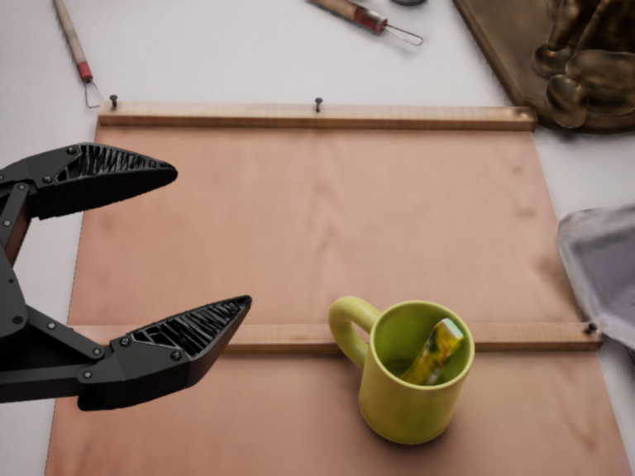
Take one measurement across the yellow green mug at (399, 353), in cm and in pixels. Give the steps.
Real size ≈ 11.4 cm
Edge pixels: (395, 442), (402, 301)
Size in pixels = √((402 − 395)² + (442 − 301)²) = 141 px
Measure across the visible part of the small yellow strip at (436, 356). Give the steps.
Real size ≈ 2.4 cm
Edge pixels: (422, 347), (447, 364)
Size in pixels = √((447 − 422)² + (364 − 347)²) = 30 px
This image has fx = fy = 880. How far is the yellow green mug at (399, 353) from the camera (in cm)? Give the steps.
Distance from the camera = focal length × real size / size in pixels = 880 × 11.4 / 141 = 71.1 cm
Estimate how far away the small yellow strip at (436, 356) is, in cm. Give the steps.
Distance from the camera = focal length × real size / size in pixels = 880 × 2.4 / 30 = 70.4 cm
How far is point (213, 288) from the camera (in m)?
0.80
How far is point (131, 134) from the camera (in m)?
0.92
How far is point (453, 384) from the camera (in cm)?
64.0
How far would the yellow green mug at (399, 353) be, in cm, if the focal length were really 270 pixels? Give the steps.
Distance from the camera = focal length × real size / size in pixels = 270 × 11.4 / 141 = 21.8 cm
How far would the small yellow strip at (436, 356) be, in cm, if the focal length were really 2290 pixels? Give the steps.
Distance from the camera = focal length × real size / size in pixels = 2290 × 2.4 / 30 = 183.2 cm
